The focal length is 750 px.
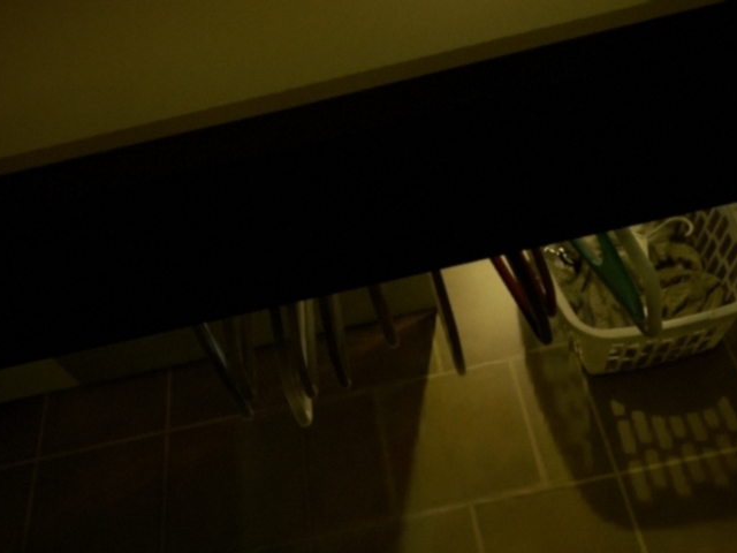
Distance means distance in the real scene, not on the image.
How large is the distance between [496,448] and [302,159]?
4.279 ft

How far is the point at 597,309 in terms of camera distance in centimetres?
158.5

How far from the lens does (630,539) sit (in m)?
1.371

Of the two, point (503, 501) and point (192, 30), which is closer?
point (192, 30)

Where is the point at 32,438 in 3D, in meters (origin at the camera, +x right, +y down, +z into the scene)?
(-0.784, 0.378, 1.773)

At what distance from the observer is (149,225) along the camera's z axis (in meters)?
0.343

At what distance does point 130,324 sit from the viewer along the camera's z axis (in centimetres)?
39.8

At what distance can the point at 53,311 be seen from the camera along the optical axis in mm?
382

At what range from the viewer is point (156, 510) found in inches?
62.96

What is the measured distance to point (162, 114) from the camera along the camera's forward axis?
29.9 cm

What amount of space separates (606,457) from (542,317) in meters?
1.103

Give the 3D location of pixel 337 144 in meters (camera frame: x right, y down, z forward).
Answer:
(-0.013, -0.056, 0.319)

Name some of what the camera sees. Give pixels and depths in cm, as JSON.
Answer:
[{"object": "white laundry basket", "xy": [594, 345], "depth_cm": 142.8}, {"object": "clothes hanger", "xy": [306, 373], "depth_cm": 48.6}]

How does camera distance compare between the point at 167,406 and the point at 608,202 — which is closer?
the point at 608,202

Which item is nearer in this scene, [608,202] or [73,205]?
[73,205]

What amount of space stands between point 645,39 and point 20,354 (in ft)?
1.129

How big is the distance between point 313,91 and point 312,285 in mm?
128

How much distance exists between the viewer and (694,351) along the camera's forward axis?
5.054 feet
